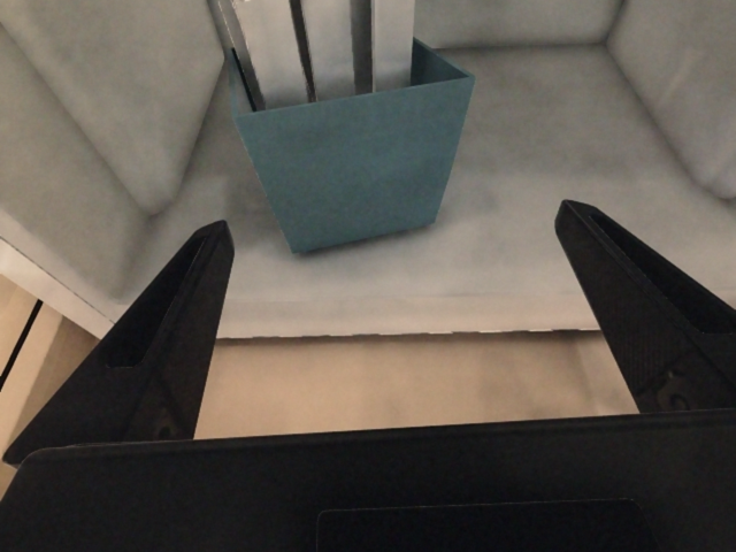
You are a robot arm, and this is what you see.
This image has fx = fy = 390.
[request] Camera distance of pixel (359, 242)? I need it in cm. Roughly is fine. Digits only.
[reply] 20
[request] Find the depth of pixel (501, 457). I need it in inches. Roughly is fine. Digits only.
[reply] 2
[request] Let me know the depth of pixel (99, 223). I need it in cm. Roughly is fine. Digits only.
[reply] 17
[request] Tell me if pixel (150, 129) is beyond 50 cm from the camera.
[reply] no
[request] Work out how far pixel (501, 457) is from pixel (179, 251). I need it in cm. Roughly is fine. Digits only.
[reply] 9
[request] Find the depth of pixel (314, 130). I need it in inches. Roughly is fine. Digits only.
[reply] 5
